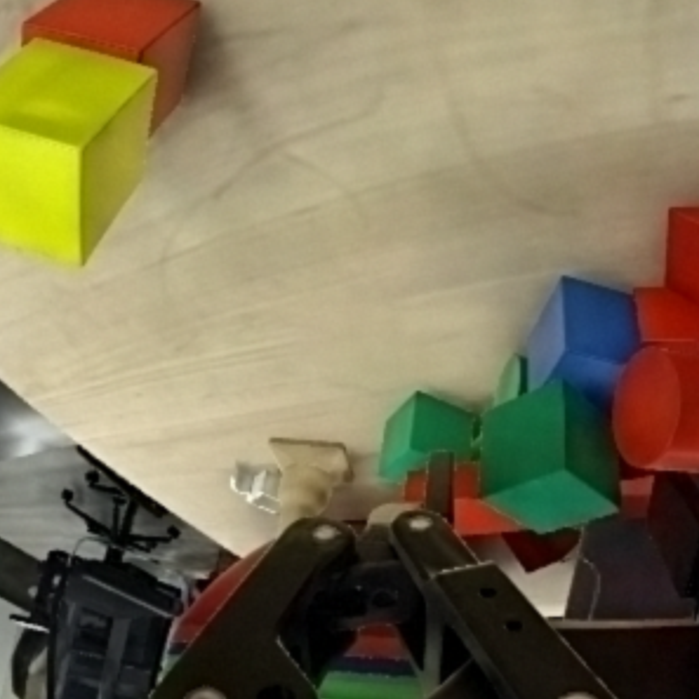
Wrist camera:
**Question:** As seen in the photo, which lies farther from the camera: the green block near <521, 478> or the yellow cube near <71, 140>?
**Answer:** the green block

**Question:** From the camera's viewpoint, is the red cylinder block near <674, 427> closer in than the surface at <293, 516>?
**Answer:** yes

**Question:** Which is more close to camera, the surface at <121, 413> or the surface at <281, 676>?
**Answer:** the surface at <281, 676>

